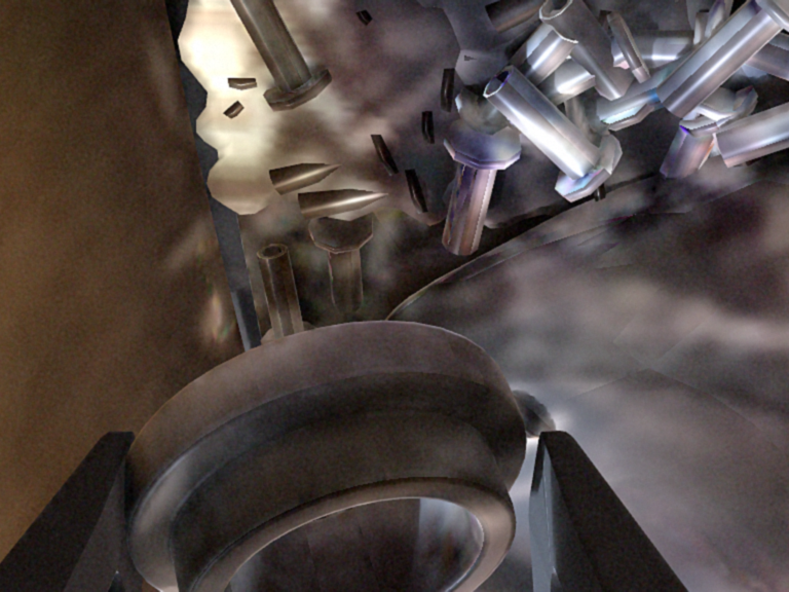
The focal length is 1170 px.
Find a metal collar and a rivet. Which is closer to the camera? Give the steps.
Metal collar: pixel (419, 465), depth ≈ 11.1 cm
Rivet: pixel (291, 325), depth ≈ 23.2 cm
Comparison: 11.1 < 23.2
Answer: metal collar
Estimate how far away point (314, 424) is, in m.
0.113
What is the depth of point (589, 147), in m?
0.179
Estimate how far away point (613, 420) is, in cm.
20.0
